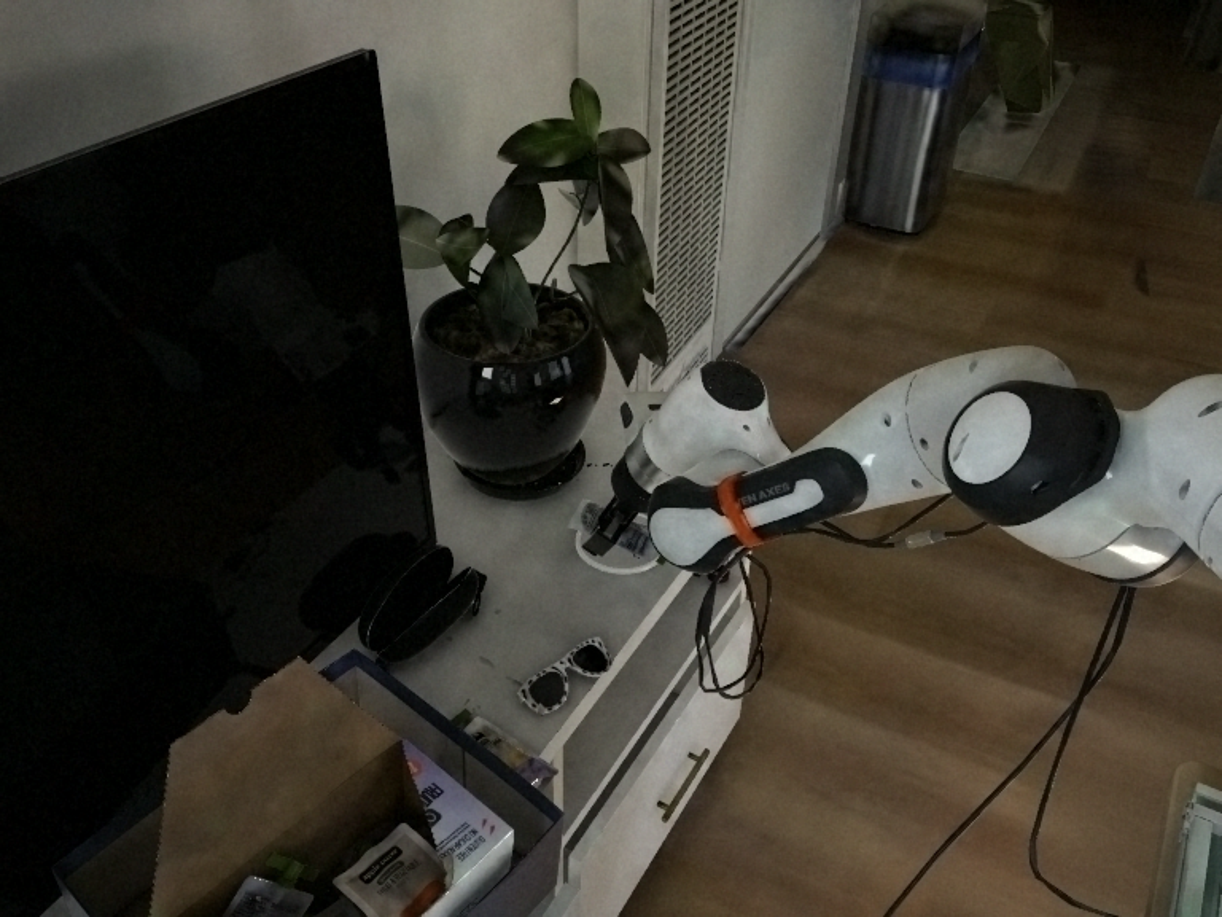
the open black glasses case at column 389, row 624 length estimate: 0.16 m
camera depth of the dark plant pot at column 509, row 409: 1.31 m
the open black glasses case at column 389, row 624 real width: 0.10 m
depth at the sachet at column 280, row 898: 0.88 m
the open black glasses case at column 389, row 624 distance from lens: 1.23 m
